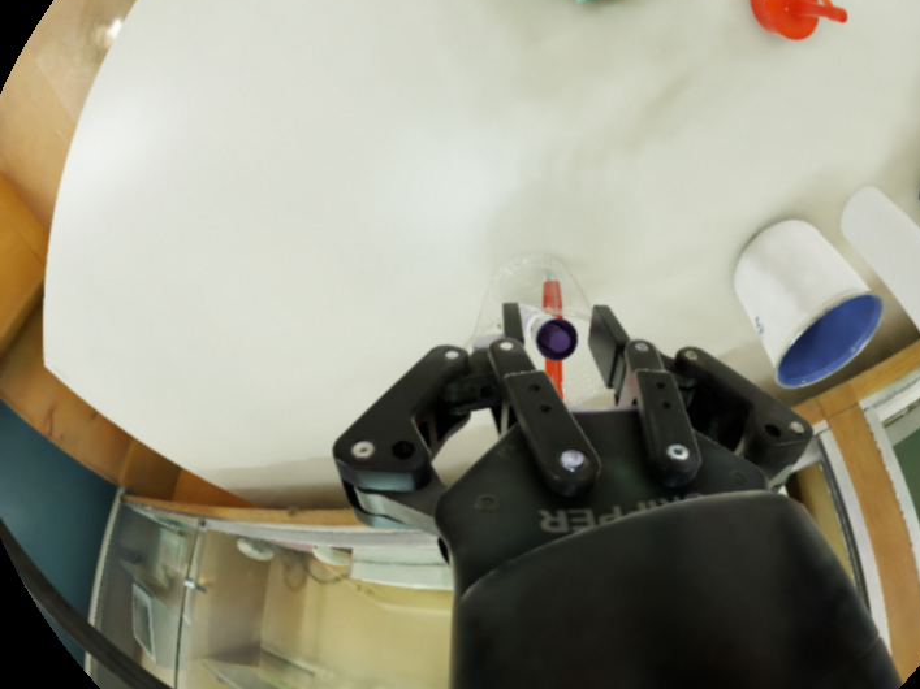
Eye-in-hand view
[request] Should you shift left or right to be lined up with the white bottle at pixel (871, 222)?
[reply] right
[request] What depth would a depth sensor at the camera report for the white bottle, in cm? Just the number.
[reply] 17.3
[request] What's the spacing between the jaw tips and the spot at pixel (312, 66), in cm? Just the number.
[reply] 18.3
[request] Is my hand nearer to the spot at pixel (439, 59) or to the spot at pixel (348, 297)?
[reply] spot at pixel (439, 59)
